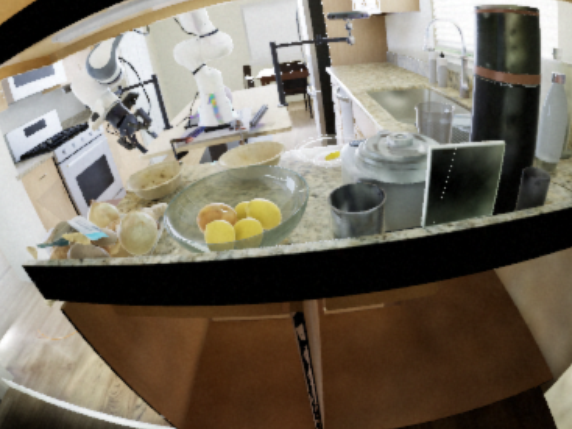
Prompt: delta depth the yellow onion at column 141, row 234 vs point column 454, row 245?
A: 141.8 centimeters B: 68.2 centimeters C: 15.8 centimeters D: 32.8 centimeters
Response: C

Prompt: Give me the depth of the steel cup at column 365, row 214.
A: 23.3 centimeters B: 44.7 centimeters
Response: B

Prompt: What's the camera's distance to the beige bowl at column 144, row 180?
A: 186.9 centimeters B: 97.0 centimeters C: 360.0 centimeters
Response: B

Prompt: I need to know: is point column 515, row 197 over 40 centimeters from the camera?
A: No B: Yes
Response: B

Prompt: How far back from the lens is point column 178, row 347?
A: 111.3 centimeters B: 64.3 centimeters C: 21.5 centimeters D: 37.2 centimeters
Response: A

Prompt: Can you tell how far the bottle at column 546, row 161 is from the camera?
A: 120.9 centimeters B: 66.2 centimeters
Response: B

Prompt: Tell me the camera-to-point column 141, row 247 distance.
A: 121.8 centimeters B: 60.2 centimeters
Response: B

